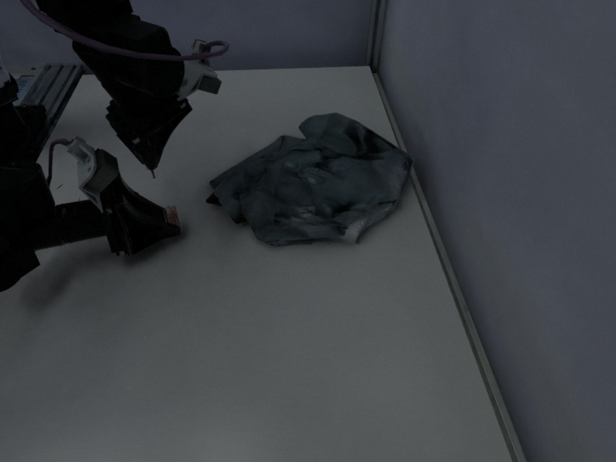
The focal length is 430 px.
Give an estimate of the distance between the point at 388,67 and the crumpled grey cloth at 338,150.
=> around 40.7 centimeters
Give an estimate of the distance between the point at 250,275 and the point at 330,443.
=> around 26.3 centimeters
Give an estimate of the distance between the point at 16,33 and the point at 119,130.
=> around 72.3 centimeters
Give an estimate of the distance between the point at 419,21 and the point at 160,189.
=> around 57.9 centimeters
depth from camera for the crumpled grey cloth at 338,150
=> around 74.6 centimeters
Less than 36 centimeters between the lens and the point at 119,130?
=> no
